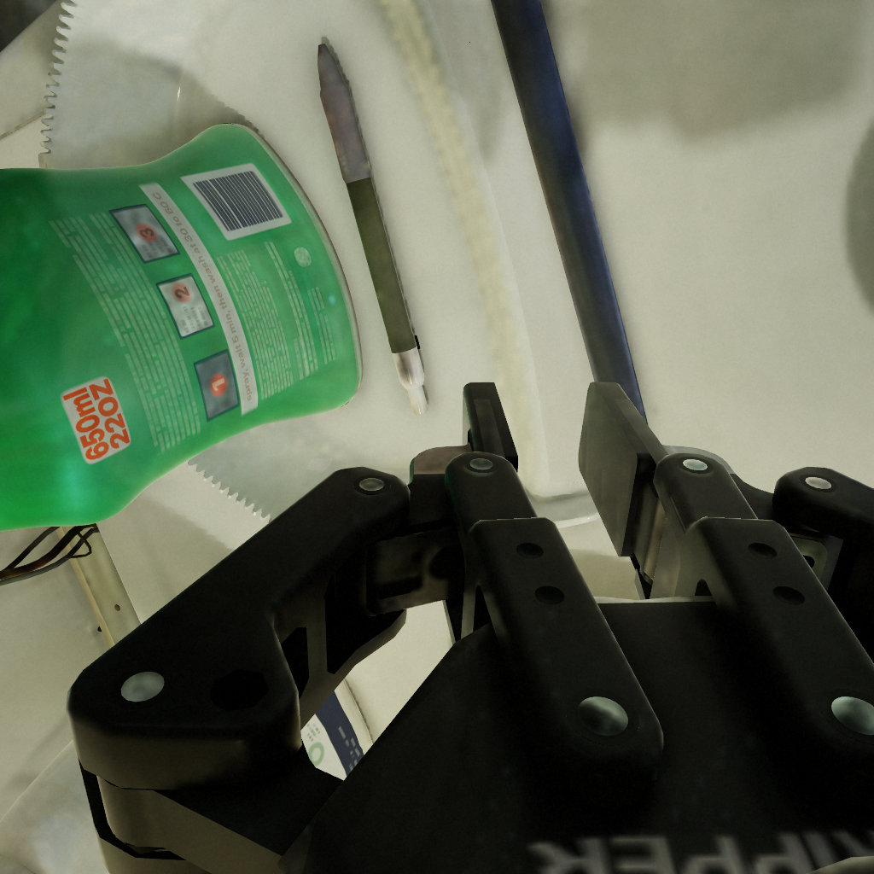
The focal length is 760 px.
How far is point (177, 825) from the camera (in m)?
0.079
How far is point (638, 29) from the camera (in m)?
0.234
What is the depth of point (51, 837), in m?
0.299
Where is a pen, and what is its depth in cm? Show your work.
Location: (400, 344)
Edge pixels: (321, 44), (423, 414)
Span in pixels = √((423 - 321)² + (414 - 44)²) = 384 px
Physical span ≈ 14.2 cm
Distance = focal length × physical span / span in pixels = 760 × 14.2 / 384 = 28.1 cm
